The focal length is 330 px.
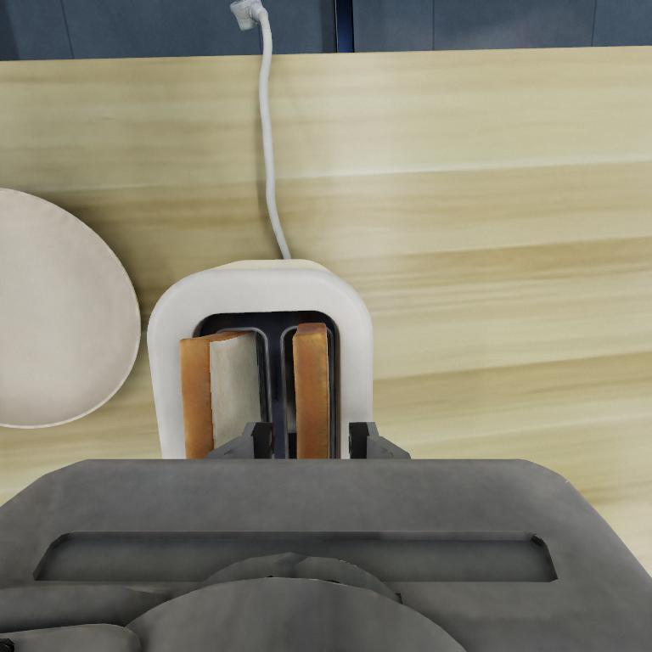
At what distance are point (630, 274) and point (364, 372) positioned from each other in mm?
377

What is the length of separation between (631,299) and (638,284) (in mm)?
18

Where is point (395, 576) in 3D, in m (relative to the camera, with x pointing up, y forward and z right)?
(-0.067, 0.090, 0.019)

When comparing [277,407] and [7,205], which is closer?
[277,407]

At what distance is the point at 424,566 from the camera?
92 millimetres

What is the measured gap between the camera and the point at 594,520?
0.343 feet

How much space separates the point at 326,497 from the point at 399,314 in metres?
0.270

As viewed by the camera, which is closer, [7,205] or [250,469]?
[250,469]

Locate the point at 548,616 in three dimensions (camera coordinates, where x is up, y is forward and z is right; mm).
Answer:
(-67, 77, 51)

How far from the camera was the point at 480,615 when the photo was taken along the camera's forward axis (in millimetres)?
77

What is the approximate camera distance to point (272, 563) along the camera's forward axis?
0.077m

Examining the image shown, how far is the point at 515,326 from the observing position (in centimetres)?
37.9

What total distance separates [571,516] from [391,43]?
3.889 ft

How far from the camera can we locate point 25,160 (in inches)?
11.63

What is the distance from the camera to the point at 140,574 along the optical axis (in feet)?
0.295

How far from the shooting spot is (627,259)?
37.4cm

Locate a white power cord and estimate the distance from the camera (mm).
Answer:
[269,197], 277 mm

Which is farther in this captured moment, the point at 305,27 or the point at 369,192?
the point at 305,27
